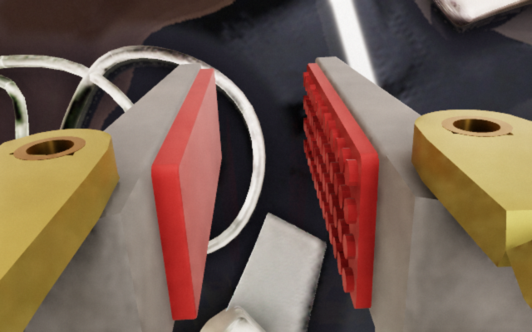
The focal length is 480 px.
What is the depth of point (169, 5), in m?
0.126
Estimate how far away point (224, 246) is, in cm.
11.8
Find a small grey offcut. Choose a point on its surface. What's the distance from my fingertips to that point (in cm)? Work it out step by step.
Where the fingertips would meet: at (260, 115), depth ≈ 10.6 cm
Small grey offcut: at (268, 298), depth ≈ 11.4 cm
Ahead = object depth − fingertip depth = 11.4 − 10.6 = 0.8 cm
Right of the fingertips ≈ 0.2 cm
Down from the fingertips ≈ 4.3 cm
Straight-line distance = √(ahead² + right² + down²) = √(0.8² + 0.2² + 4.3²) = 4.4 cm
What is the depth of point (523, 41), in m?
0.125
